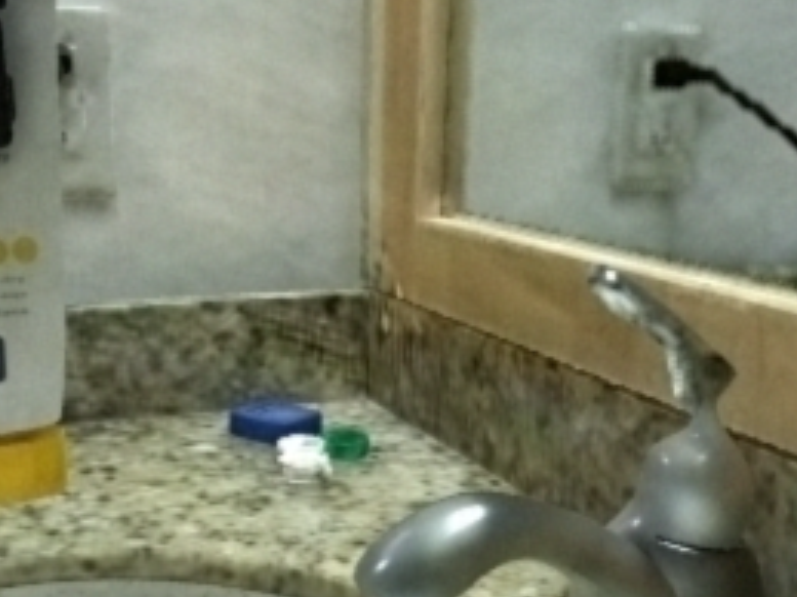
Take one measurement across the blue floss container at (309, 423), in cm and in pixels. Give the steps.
Real span ≈ 6.0 cm
Opposite edges: (228, 423), (322, 423)
Apparent span = 322 - 228 = 94 px
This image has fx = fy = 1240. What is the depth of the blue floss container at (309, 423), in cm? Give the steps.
Distance from the camera = focal length × real span / apparent span = 1240 × 6.0 / 94 = 79.1 cm
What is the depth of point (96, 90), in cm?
78.1
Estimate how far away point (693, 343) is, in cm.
42.6
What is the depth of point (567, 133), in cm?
64.4
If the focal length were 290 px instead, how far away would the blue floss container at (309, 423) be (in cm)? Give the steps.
Distance from the camera = focal length × real span / apparent span = 290 × 6.0 / 94 = 18.5 cm
